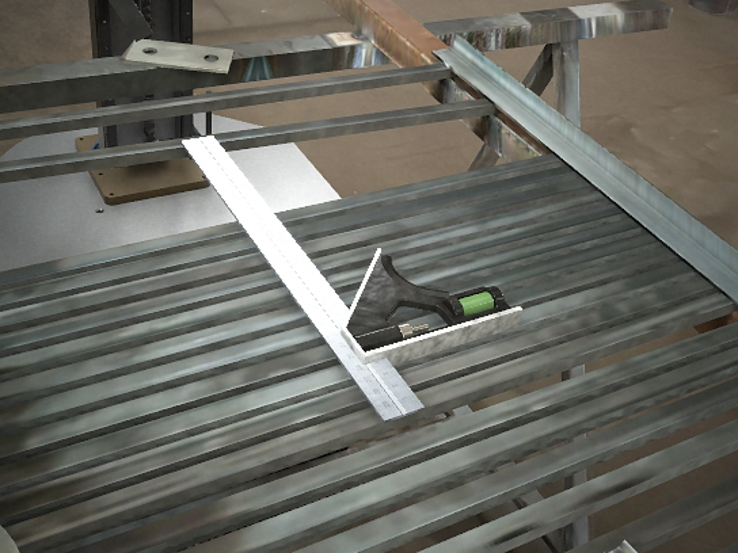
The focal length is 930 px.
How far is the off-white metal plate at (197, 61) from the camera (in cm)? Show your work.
True size ~ 10.1 cm
Edges: (126, 50), (231, 60)
Size in the image = sqrt((231 - 126)**2 + (60 - 50)**2) = 105 px
Depth = focal length * true size / size in the image = 930 * 10.1 / 105 = 89.5 cm
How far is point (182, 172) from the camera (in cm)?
149.2
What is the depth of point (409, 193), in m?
0.680
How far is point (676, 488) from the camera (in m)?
1.635
